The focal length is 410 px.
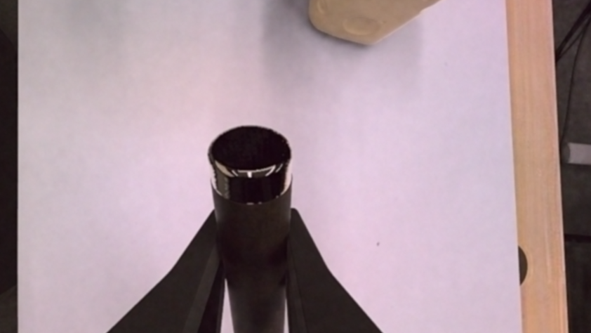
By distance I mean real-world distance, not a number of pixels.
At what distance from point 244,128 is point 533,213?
529mm

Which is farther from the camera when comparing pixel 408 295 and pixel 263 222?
pixel 408 295

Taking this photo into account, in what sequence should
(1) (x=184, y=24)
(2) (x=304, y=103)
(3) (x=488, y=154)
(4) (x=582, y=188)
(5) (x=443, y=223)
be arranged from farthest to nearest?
(4) (x=582, y=188), (3) (x=488, y=154), (5) (x=443, y=223), (2) (x=304, y=103), (1) (x=184, y=24)

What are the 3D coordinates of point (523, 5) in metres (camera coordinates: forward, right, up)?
(0.541, 0.287, 0.202)

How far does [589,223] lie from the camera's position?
1.430 meters

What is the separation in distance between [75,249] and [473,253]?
396 millimetres

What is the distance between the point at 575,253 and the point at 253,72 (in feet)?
4.753

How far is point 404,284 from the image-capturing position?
0.421 meters

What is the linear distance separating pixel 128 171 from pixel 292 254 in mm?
277

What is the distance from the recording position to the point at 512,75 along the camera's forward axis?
20.69 inches

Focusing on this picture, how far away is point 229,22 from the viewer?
0.377 metres

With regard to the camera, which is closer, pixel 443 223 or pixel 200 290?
pixel 200 290

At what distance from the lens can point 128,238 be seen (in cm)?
33.0

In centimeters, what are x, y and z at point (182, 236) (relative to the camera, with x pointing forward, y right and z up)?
(34.6, -9.8, -6.0)

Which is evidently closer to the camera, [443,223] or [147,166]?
[147,166]

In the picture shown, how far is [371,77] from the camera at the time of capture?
0.427 metres

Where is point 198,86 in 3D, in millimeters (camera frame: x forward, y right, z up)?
(362, -86, 71)

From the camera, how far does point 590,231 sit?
1.429m

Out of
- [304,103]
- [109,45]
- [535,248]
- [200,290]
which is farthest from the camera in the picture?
[535,248]

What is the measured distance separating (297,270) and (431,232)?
379mm

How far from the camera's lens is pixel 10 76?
2.559 feet

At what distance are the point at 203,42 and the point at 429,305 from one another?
345 millimetres

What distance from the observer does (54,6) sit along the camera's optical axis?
323mm
